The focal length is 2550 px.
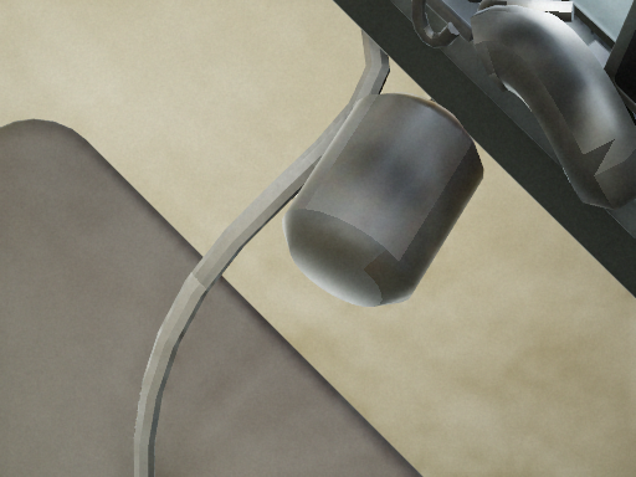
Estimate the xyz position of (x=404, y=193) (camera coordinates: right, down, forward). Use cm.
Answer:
(1.9, -1.0, 56.3)

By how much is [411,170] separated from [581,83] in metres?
0.057

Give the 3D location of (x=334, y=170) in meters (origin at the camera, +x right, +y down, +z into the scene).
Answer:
(0.004, -0.015, 0.568)

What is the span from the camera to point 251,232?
59.1 centimetres

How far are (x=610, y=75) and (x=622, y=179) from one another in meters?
0.025

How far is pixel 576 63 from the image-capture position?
20.66 inches

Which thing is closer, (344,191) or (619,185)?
(619,185)

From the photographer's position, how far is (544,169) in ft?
1.844

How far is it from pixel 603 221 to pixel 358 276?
0.182 ft

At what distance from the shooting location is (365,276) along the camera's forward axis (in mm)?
564

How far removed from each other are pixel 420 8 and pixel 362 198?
44 millimetres

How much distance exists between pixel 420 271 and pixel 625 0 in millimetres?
77

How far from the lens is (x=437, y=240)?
571 mm

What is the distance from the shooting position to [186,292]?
1.980 ft

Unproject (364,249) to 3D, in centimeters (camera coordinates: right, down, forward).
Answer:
(1.0, 0.2, 55.9)

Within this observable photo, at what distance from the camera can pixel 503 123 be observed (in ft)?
1.854

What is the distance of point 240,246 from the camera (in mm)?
592

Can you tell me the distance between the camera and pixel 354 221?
1.832 feet

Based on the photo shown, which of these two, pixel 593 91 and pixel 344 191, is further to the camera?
pixel 344 191
